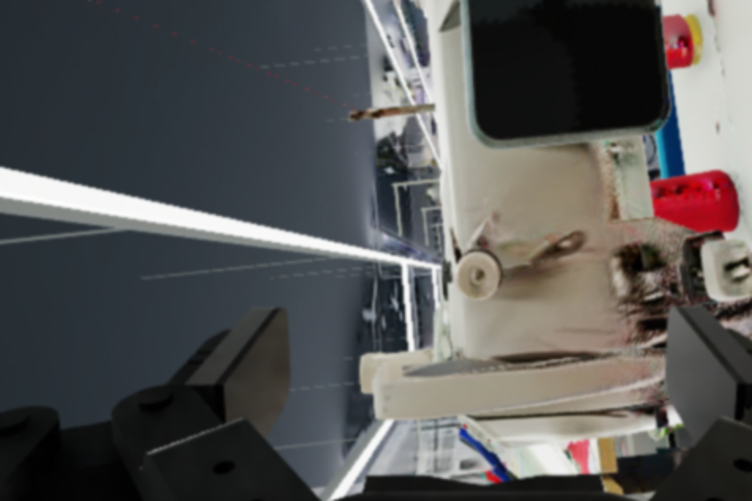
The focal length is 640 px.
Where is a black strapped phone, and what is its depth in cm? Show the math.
Position in the image: (554, 59)
Edges: (463, 68), (665, 48)
Size in the image = sqrt((665 - 463)^2 + (68 - 48)^2) = 203 px
Physical size ≈ 7.3 cm
Distance = focal length * physical size / size in the image = 640 * 7.3 / 203 = 23.0 cm
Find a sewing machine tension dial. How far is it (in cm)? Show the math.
Position in the image: (478, 257)
Edges: (476, 252), (476, 299)
Size in the image = 299 - 252 = 47 px
Physical size ≈ 1.6 cm
Distance = focal length * physical size / size in the image = 640 * 1.6 / 47 = 21.8 cm
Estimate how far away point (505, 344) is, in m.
0.235
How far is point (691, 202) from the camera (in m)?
0.490
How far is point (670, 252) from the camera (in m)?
0.237
